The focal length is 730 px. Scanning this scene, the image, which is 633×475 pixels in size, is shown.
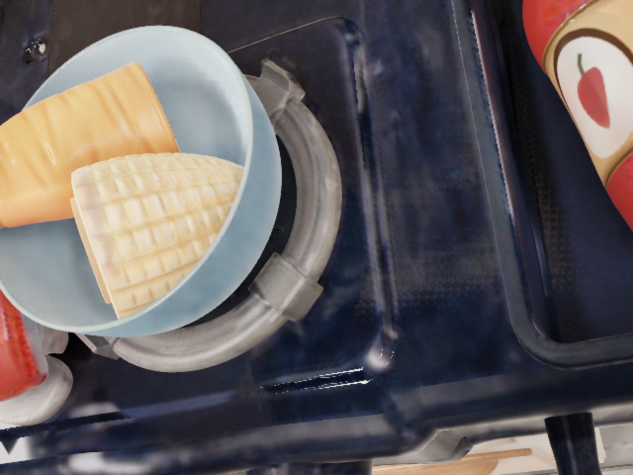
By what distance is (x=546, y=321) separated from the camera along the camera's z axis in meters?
0.17

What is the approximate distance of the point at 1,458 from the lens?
19.5 cm

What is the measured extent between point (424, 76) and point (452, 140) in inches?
0.77

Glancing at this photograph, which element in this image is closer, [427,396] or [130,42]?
[427,396]

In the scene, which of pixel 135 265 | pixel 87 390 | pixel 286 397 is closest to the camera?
pixel 135 265

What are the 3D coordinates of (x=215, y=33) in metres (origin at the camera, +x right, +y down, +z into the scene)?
(-0.030, -0.059, 0.214)

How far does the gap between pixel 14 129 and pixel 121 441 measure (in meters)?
0.08

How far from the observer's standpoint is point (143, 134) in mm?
163

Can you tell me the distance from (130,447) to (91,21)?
5.40 inches

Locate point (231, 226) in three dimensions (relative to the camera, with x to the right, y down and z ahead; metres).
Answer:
(-0.017, -0.002, 0.144)

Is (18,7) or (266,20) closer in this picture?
(266,20)

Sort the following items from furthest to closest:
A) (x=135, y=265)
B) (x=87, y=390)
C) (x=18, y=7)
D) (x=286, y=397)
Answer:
(x=18, y=7)
(x=87, y=390)
(x=286, y=397)
(x=135, y=265)

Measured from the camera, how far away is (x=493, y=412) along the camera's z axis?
0.15 meters

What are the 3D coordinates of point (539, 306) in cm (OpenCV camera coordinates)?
(4.9, 1.5, 16.2)

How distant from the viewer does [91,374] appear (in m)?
0.19

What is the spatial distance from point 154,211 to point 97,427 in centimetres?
7.3

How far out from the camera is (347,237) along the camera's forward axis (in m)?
0.17

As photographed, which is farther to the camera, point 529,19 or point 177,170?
point 529,19

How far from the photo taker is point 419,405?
15.6cm

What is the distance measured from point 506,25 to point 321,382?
0.11 m

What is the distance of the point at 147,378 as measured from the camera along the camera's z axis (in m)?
0.18

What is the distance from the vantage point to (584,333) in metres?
0.17

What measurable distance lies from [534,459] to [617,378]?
149 millimetres
